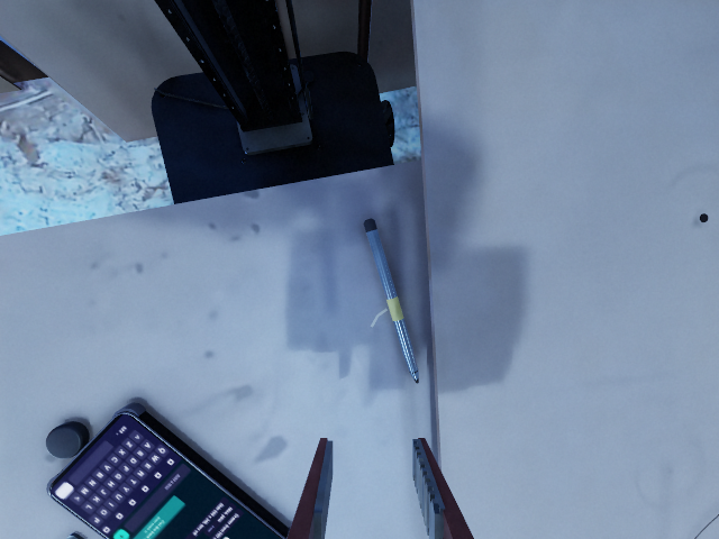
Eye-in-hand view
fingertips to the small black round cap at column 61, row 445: 0.211 meters
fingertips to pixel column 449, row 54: 0.229 meters
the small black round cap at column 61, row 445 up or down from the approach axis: down
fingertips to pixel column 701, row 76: 0.309 meters
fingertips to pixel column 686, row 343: 0.226 meters
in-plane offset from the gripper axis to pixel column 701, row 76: right 0.213 meters, up 0.222 meters
